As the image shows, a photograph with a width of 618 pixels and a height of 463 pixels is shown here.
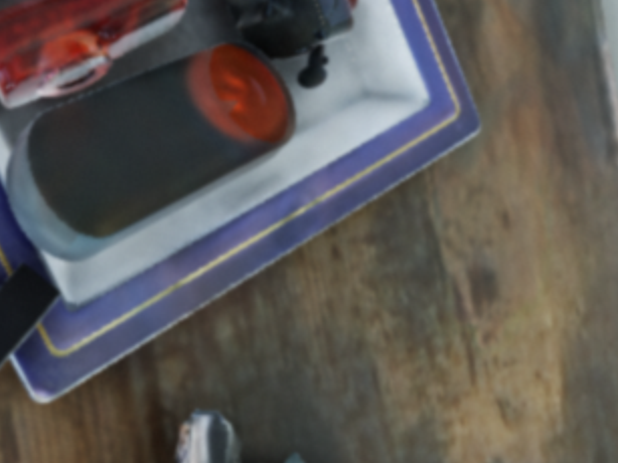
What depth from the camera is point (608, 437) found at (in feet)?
1.141

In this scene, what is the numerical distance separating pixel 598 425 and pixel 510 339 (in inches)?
2.43

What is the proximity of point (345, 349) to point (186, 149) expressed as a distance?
10.2 cm

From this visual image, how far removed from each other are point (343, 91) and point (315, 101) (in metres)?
0.011

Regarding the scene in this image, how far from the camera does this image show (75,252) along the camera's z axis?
7.75 inches

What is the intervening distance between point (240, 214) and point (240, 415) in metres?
0.069

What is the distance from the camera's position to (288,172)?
247mm

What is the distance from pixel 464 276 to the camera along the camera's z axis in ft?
1.008

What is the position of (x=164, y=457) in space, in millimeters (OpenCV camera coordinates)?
(-43, 66, 253)

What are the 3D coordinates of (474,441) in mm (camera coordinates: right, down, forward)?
(61, 77, 312)

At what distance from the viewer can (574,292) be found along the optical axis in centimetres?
33.6

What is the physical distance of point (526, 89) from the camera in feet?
1.049

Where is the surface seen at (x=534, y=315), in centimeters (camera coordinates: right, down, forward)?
(8.7, 3.2, 32.5)

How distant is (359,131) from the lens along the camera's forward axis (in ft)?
0.849

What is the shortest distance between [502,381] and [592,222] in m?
0.077

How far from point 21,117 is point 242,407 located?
11.0 centimetres

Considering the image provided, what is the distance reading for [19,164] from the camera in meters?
0.190

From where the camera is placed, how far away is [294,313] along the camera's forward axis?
0.896ft
